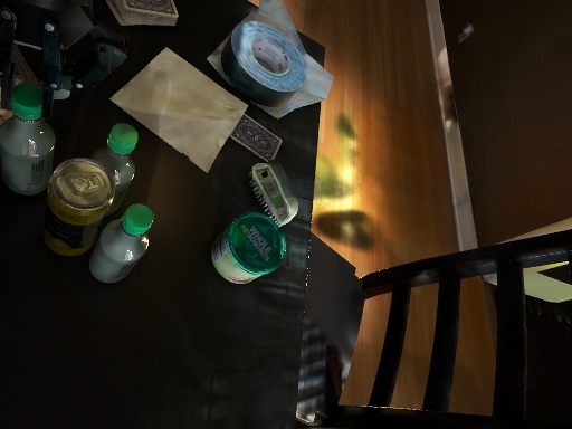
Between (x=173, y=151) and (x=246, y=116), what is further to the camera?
(x=246, y=116)

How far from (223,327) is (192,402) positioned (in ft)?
0.321

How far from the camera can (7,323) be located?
0.424m

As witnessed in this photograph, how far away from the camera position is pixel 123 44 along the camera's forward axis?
1.058ft

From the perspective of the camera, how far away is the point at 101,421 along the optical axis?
1.424 ft

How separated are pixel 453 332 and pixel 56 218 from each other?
74.2 cm

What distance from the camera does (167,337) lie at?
1.644ft

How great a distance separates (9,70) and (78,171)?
9.7 cm

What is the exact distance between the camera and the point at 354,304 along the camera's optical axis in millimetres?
1049

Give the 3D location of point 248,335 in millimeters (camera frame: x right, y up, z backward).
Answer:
(-52, -168, -557)

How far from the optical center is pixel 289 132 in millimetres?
750

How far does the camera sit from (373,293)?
1.073m

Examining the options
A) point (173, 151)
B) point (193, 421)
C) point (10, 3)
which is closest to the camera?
point (10, 3)

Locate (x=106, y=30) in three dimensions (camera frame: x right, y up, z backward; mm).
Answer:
(-139, 142, -313)

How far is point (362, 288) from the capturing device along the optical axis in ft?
3.550

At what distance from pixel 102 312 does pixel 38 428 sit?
12.6 cm

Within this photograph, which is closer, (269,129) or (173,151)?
(173,151)
